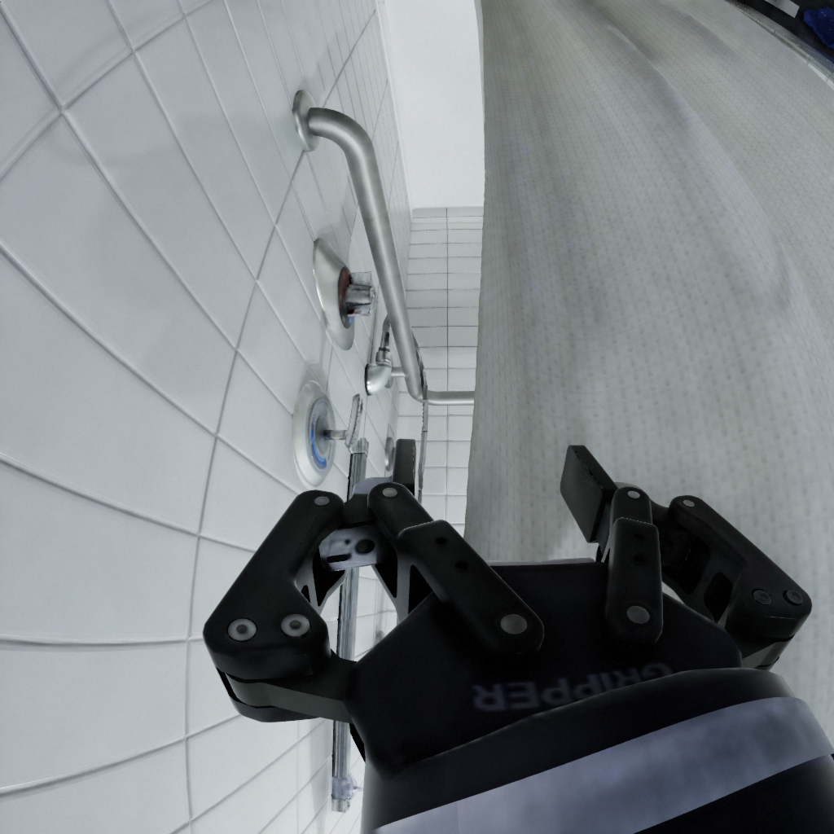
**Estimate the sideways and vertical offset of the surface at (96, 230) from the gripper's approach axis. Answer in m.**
Left 0.192 meters / up 0.106 meters

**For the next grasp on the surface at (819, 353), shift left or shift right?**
Right

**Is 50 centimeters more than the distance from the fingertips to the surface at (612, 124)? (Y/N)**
Y

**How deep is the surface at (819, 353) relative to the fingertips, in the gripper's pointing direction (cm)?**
0.8 centimeters

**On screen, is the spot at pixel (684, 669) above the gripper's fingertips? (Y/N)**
N

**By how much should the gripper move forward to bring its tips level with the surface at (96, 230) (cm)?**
3.4 centimeters

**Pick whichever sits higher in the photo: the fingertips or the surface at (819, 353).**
The surface at (819, 353)

